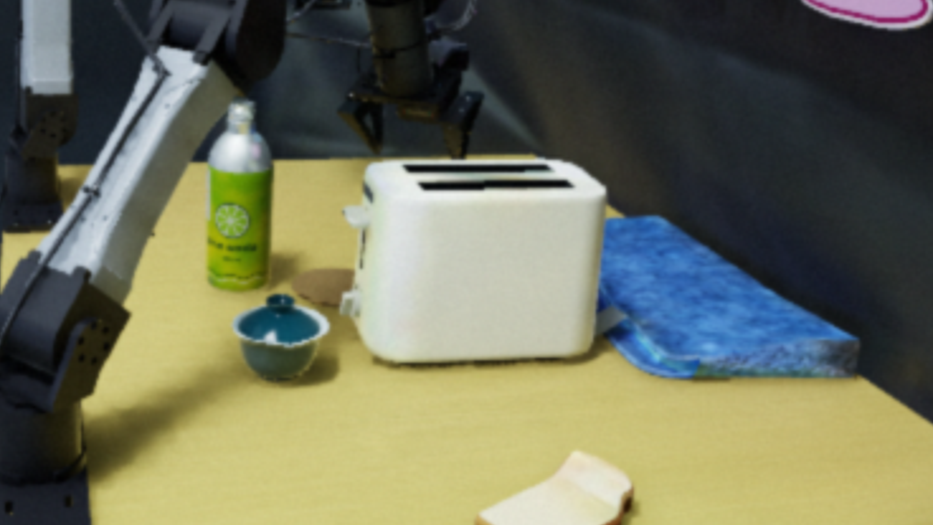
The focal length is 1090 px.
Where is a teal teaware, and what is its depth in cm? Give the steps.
Pixel: (292, 320)
Opposite edges: (240, 319), (316, 319)
Size in pixels = 316 - 240 = 76 px
Real size ~ 6.7 cm
Distance from the camera = focal length * real size / size in pixels = 1090 * 6.7 / 76 = 96.1 cm
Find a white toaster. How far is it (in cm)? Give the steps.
Pixel: (475, 242)
Opposite edges: (355, 262), (600, 262)
Size in pixels = 600 - 355 = 245 px
Real size ~ 22.8 cm
Distance from the camera = focal length * real size / size in pixels = 1090 * 22.8 / 245 = 101.4 cm
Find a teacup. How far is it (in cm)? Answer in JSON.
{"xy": [257, 361], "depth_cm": 95.9}
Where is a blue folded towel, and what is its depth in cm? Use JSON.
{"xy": [680, 287], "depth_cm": 116.1}
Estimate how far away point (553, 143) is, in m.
1.706
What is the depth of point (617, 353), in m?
1.072
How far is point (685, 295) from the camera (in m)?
1.144
